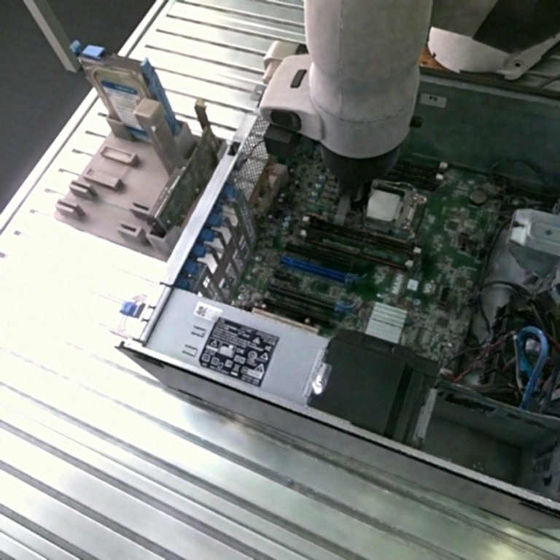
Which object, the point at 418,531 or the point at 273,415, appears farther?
the point at 418,531

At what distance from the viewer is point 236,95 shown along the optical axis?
2.770ft

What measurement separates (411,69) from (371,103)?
0.120 ft

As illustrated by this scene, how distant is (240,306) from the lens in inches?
25.91

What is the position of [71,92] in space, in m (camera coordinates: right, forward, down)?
(-0.833, 2.081, -0.748)

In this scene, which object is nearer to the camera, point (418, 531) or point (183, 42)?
point (418, 531)

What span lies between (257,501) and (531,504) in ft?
0.969

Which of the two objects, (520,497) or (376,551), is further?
(376,551)

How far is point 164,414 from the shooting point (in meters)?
0.636

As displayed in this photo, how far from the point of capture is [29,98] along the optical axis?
2093 millimetres

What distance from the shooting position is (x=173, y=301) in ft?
1.671

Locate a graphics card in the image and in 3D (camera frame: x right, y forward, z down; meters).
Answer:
(187, 180), at (-0.123, 0.699, -0.133)

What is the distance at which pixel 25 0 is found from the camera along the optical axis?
1850 mm

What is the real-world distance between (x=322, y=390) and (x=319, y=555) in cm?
21.9

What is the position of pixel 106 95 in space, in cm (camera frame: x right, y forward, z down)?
(-24.5, 74.0, -26.2)

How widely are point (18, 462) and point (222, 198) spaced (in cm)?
40.3

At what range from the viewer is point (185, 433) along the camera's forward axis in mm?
636

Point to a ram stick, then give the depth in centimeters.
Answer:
[362,249], 65.0 centimeters

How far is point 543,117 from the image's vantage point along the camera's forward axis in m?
0.580
